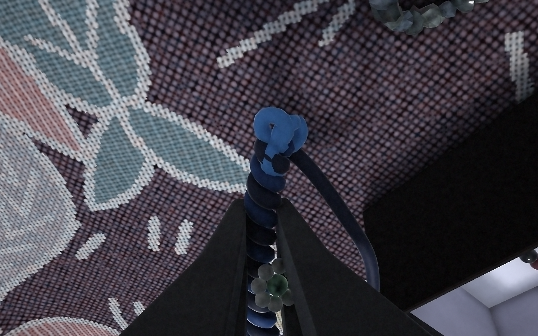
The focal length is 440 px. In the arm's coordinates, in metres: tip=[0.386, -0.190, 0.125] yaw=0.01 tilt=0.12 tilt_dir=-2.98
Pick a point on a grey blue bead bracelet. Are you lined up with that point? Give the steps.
Grey blue bead bracelet: at (417, 18)
Going straight down, the gripper lands at: (277, 93)
Offset right in the image ≈ 0.046 m
Offset up in the image ≈ 0.034 m
Image right, in the arm's axes = (cos(yaw), sin(yaw)) = (cos(0.01), sin(0.01)) = (1.000, 0.010)
Image up, in the arm's axes = (-sin(yaw), cos(yaw)) = (-0.010, 1.000)
Move = offset right × image right + offset up × image up = 0.046 × (1.000, 0.010) + 0.034 × (-0.010, 1.000) = (0.046, 0.034) m
Goal = tip + move = (0.386, -0.190) + (0.046, 0.034) = (0.432, -0.156) m
Length of the move = √(0.046² + 0.034²) = 0.057 m
Lined up (within 0.02 m)? 0.057 ≥ 0.02, so no
